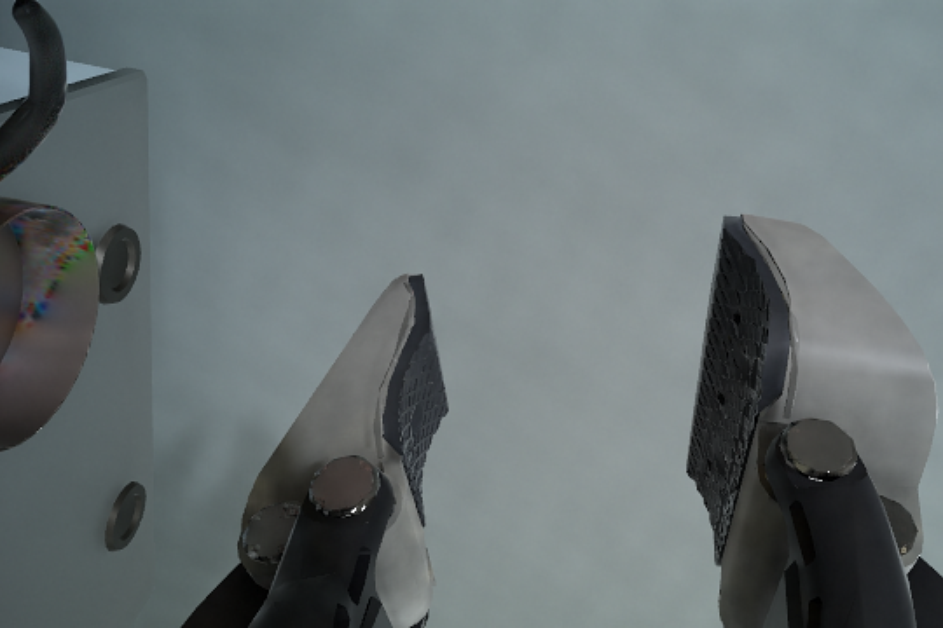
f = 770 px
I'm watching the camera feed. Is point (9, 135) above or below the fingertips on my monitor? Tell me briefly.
In the image, point (9, 135) is above the fingertips.

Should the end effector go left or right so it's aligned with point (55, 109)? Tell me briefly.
For point (55, 109), it's left.

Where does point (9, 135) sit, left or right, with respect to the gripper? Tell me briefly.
Point (9, 135)? left.

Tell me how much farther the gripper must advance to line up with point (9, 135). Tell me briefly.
About 7.5 in along the axis.

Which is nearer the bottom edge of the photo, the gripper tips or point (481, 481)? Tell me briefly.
Point (481, 481) is nearer the bottom of the photo than the gripper tips.

